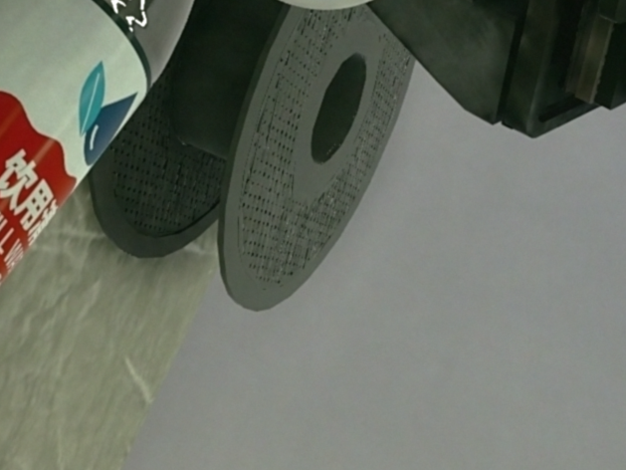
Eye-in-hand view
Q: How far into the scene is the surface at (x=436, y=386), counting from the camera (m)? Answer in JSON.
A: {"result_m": 0.579}
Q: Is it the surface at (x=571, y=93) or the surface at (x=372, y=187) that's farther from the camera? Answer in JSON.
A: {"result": "surface at (x=372, y=187)"}
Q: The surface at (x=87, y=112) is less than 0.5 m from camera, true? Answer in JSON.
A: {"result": true}
